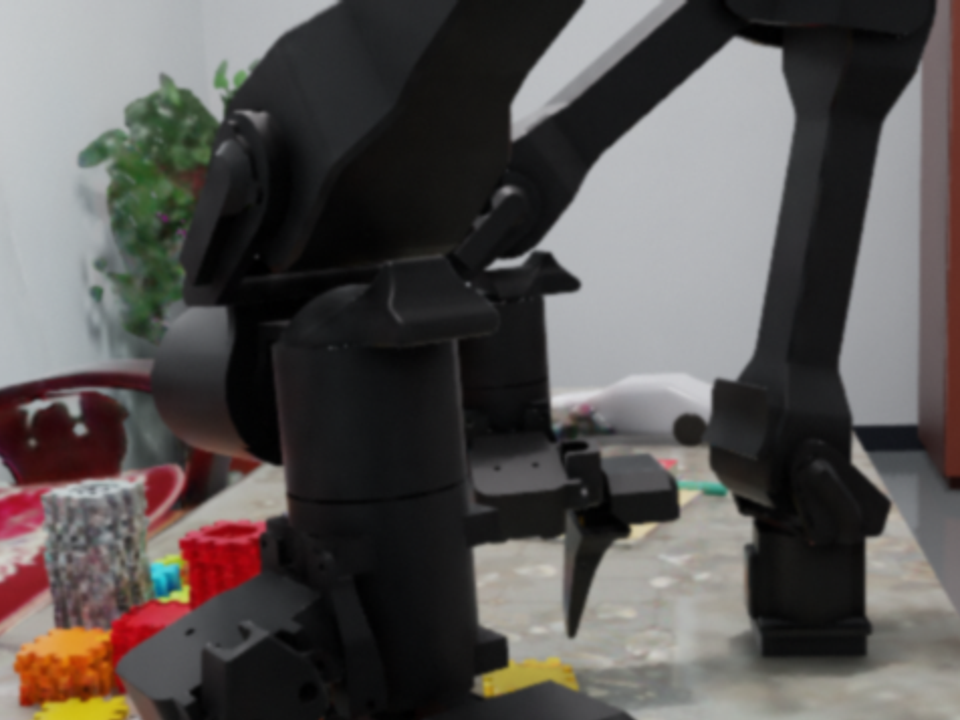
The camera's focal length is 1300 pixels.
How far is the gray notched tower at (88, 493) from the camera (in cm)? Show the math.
True size ≈ 6.8 cm
Edges: (40, 498), (145, 489)
Apparent size = sqrt((145 - 40)^2 + (498 - 489)^2) = 105 px
Distance from the camera = focal length * true size / apparent size = 1300 * 6.8 / 105 = 84.2 cm
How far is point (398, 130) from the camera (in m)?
0.34
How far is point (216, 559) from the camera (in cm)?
78.3
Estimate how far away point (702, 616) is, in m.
0.88
